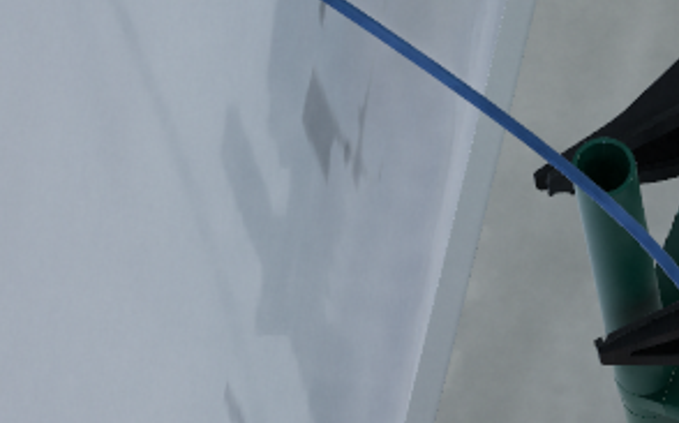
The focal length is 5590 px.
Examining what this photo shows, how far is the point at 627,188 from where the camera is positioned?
1.760 m

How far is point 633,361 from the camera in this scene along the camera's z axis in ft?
6.081

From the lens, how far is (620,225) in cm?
178.2

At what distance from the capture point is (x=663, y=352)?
1854 millimetres

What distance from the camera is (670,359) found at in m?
1.857

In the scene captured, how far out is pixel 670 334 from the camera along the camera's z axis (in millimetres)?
1837

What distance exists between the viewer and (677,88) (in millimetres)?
1856

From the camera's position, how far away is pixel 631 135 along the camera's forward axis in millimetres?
1858

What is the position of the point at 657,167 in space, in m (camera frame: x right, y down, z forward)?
(0.107, -0.015, 1.889)

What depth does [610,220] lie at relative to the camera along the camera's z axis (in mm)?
1777
